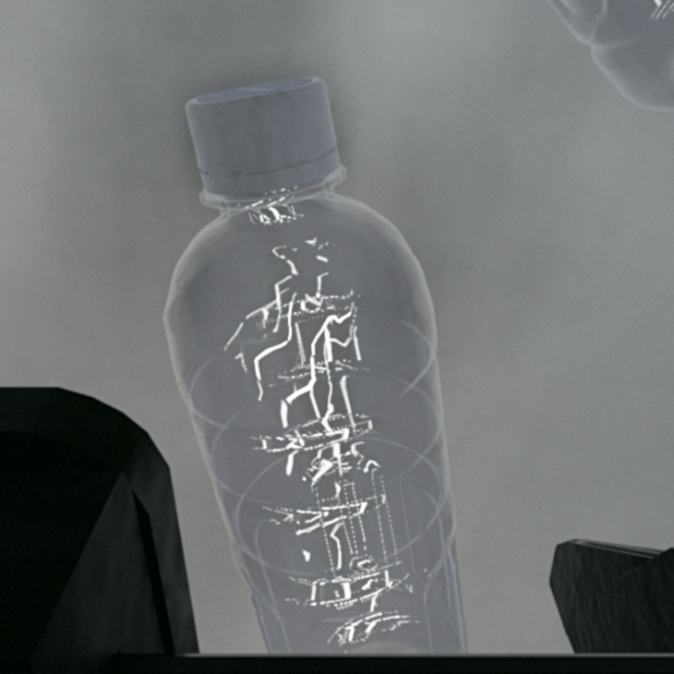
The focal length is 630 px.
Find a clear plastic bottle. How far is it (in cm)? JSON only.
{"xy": [289, 356], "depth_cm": 12.5}
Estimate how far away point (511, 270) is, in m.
0.190
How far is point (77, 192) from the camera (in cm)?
17.3
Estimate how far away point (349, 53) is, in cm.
16.1
